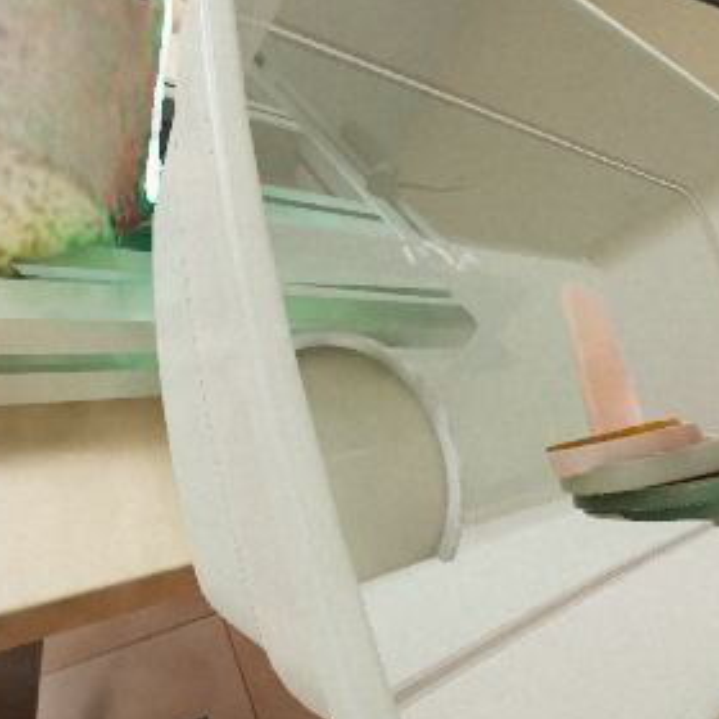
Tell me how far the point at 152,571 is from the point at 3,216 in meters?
0.11

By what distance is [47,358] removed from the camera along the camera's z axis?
6.30 inches

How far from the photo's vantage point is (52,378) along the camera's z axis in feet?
0.51

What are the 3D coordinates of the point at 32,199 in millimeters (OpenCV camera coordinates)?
(-99, -48, 145)

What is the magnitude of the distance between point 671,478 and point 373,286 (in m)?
0.15

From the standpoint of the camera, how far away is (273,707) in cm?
88.1

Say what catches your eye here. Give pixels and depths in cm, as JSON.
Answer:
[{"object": "pale pink slab", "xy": [599, 394], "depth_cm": 30.3}, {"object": "green disc", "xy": [694, 494], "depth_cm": 20.2}, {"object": "large translucent plastic bin", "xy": [340, 119], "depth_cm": 18.1}, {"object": "pale pink disc", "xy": [692, 432], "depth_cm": 22.7}]

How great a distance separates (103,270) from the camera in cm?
16.3

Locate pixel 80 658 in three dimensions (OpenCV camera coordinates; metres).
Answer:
(-0.468, 0.496, 0.811)

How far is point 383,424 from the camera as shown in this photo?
208 mm

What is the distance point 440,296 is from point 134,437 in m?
0.16

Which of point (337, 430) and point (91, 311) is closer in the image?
point (91, 311)

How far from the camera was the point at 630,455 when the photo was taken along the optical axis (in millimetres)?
222

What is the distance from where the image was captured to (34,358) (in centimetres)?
15.8

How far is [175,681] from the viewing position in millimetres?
845

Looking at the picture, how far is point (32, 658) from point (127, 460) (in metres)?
0.12
